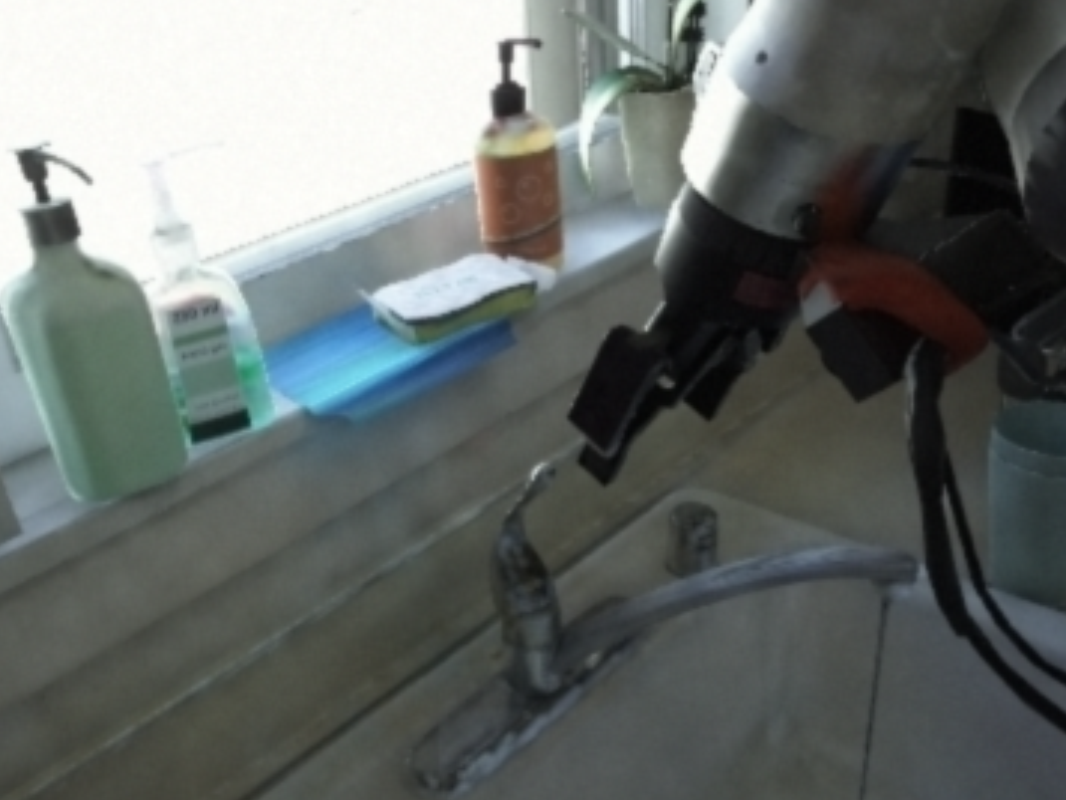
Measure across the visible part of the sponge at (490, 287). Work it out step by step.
Actual size ≈ 14.1 cm
Edges: (373, 317), (555, 272)
Apparent size = √((555 - 373)² + (317 - 272)²) = 187 px
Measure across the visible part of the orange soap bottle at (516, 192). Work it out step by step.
Actual size ≈ 6.2 cm
Edges: (478, 195), (558, 189)
Apparent size = √((558 - 478)² + (195 - 189)²) = 80 px
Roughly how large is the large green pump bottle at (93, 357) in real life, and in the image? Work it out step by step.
Actual size ≈ 14.5 cm
Edges: (53, 245), (141, 488)
Apparent size = √((141 - 53)² + (488 - 245)²) = 258 px
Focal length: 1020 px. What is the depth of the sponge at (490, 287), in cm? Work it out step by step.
Depth = focal length × actual size / apparent size = 1020 × 14.1 / 187 = 76.9 cm
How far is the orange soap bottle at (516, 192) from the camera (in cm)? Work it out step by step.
Depth = focal length × actual size / apparent size = 1020 × 6.2 / 80 = 79.0 cm
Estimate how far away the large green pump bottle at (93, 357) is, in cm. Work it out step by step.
Depth = focal length × actual size / apparent size = 1020 × 14.5 / 258 = 57.3 cm
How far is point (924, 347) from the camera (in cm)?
37.6
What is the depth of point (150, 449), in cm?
58.5
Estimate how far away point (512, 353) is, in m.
0.816
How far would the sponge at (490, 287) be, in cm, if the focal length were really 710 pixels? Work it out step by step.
Depth = focal length × actual size / apparent size = 710 × 14.1 / 187 = 53.5 cm
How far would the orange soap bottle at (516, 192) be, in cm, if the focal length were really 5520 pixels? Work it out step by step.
Depth = focal length × actual size / apparent size = 5520 × 6.2 / 80 = 427.8 cm
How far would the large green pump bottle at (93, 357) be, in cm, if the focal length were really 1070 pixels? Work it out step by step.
Depth = focal length × actual size / apparent size = 1070 × 14.5 / 258 = 60.1 cm
